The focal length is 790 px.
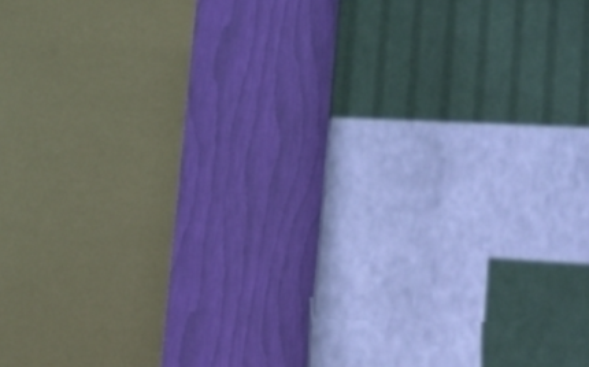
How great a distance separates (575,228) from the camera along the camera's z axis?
153 mm

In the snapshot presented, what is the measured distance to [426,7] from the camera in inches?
6.68

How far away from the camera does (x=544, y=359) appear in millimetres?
150

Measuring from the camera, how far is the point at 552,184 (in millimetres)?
156

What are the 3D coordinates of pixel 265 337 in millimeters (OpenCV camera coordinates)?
(-6, 33, 171)

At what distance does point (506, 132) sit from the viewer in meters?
0.16

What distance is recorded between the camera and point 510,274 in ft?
0.51

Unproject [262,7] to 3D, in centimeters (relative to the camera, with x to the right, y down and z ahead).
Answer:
(-0.6, -3.9, 18.4)

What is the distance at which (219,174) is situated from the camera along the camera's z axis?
180mm

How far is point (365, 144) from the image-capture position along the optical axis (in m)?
0.17

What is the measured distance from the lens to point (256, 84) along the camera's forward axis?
18.1 cm
